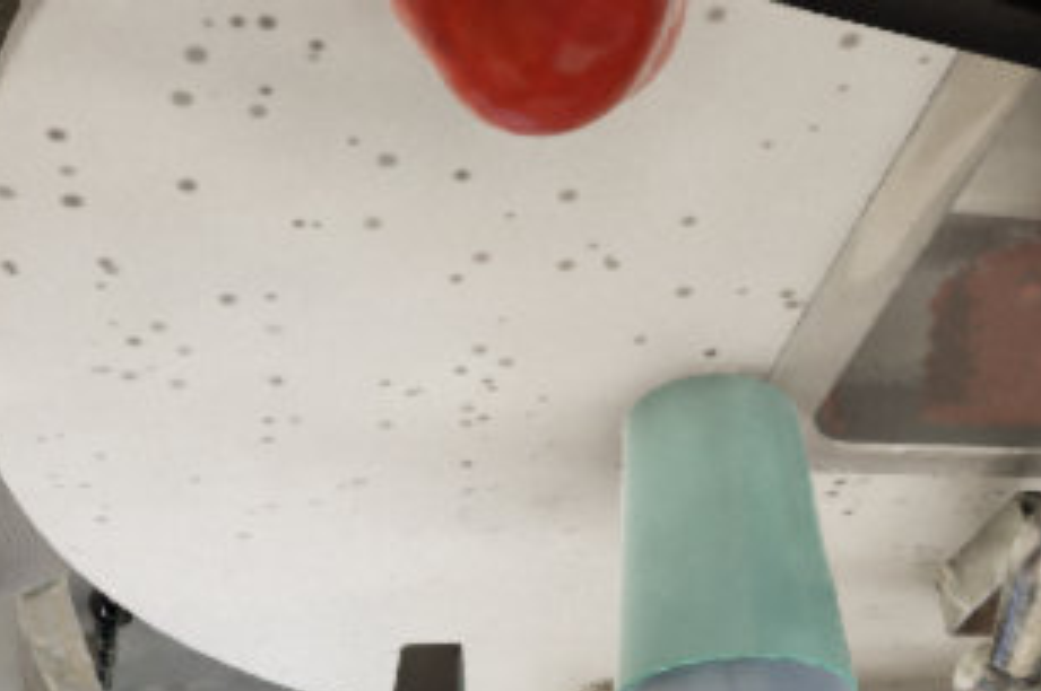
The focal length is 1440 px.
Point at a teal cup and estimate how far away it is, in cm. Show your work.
Position in the image: (720, 567)
Opposite edges: (620, 553), (823, 530)
Span in the image = √((823 - 620)² + (553 - 530)²) = 204 px
Actual span ≈ 4.1 cm
Distance from the camera = focal length · actual span / span in the image = 1440 · 4.1 / 204 = 28.9 cm
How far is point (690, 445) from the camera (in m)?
0.29
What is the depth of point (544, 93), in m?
0.17
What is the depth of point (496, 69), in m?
0.17
